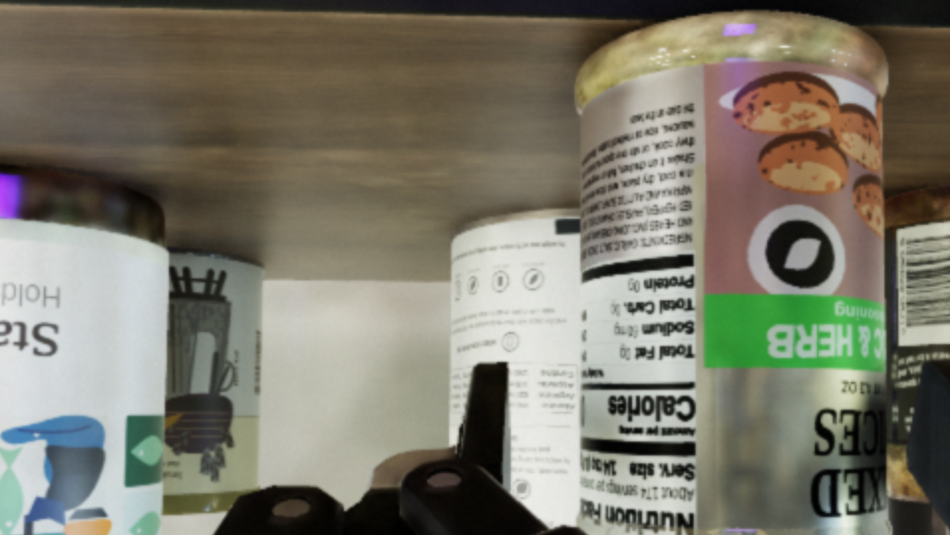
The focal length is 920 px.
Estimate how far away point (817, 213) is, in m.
0.142
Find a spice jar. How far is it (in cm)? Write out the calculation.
Pixel: (754, 366)
Opposite edges: (580, 315), (884, 312)
Size in the image = √((884 − 580)² + (315 − 312)²) = 304 px
Physical size ≈ 5.0 cm
Distance from the camera = focal length × physical size ÷ size in the image = 920 × 5.0 ÷ 304 = 15.1 cm
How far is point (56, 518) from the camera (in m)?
0.233
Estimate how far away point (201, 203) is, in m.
0.280
